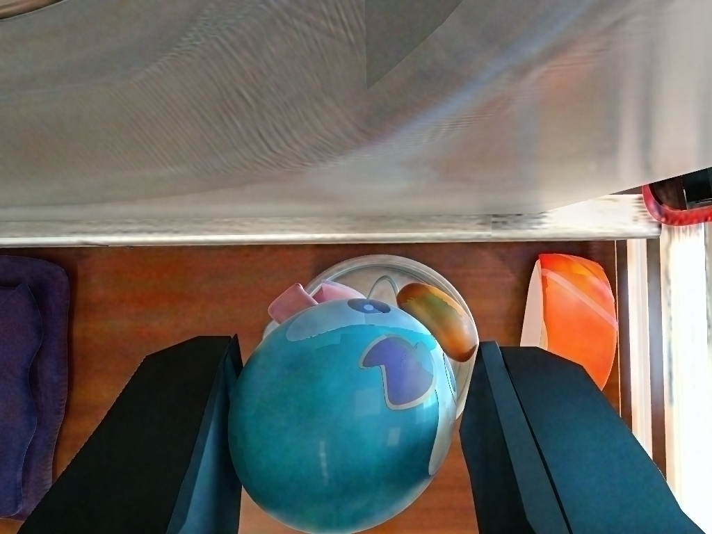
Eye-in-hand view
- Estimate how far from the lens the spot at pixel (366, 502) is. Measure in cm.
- 7.3 cm
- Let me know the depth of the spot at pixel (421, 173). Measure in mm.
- 106 mm
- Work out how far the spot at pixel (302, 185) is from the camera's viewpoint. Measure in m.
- 0.119 m
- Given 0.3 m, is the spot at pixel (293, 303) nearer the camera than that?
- Yes
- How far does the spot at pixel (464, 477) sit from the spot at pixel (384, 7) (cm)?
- 21.3 cm
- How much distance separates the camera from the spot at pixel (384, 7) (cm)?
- 6.7 cm
